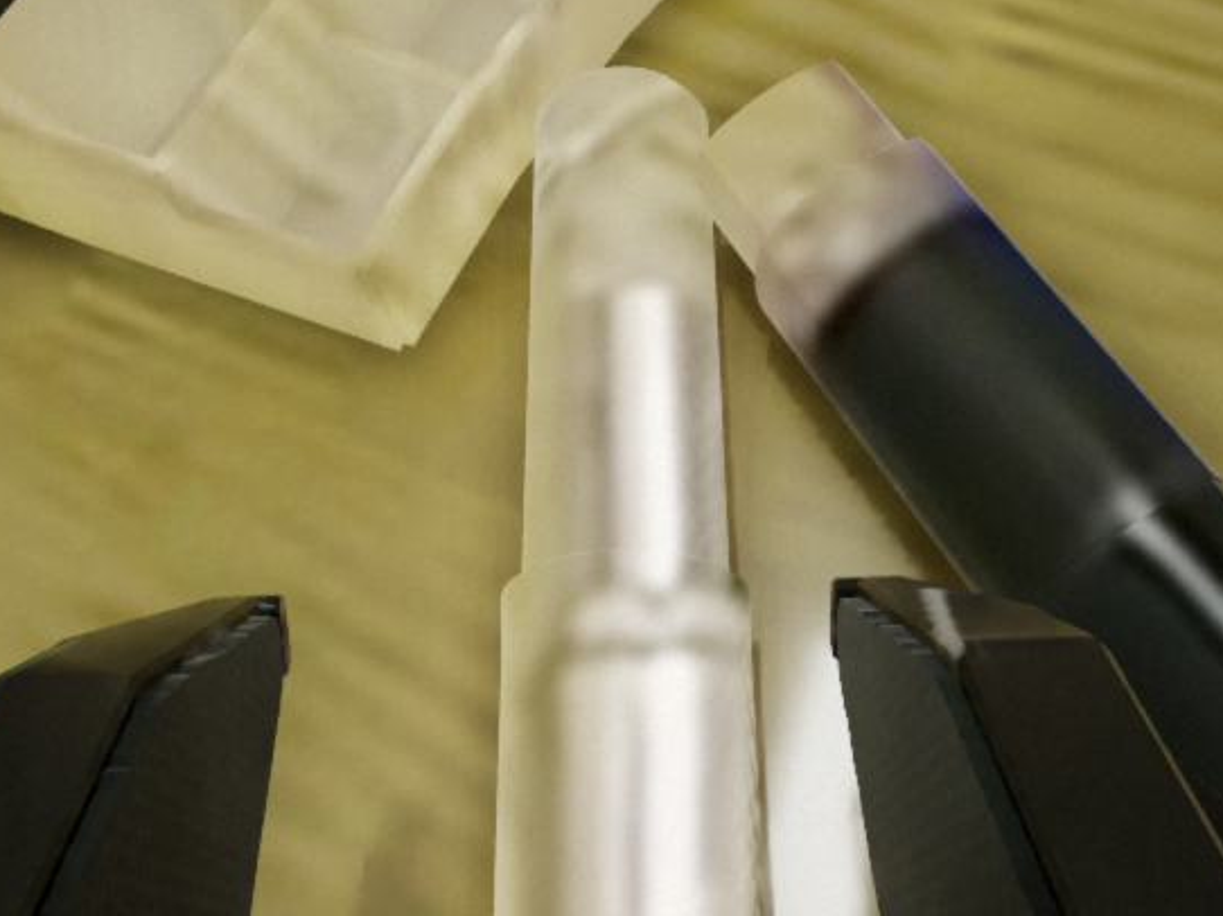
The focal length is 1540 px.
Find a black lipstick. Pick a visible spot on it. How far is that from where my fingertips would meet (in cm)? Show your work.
Where the fingertips would meet: pixel (569, 631), depth: about 10.6 cm
Black lipstick: pixel (1050, 483), depth: about 11.8 cm
Ahead = object depth - fingertip depth = 11.8 - 10.6 = 1.2 cm
Right of the fingertips: about 3.7 cm
Down from the fingertips: about -0.9 cm
Straight-line distance = sqrt(ahead^2 + right^2 + down^2) = sqrt(1.2^2 + 3.7^2 + (-0.9)^2) = 4.0 cm
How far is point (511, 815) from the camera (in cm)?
11.6
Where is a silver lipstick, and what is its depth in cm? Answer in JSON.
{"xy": [646, 472], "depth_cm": 12.6}
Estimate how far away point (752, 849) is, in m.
0.116
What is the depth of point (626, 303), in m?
0.134
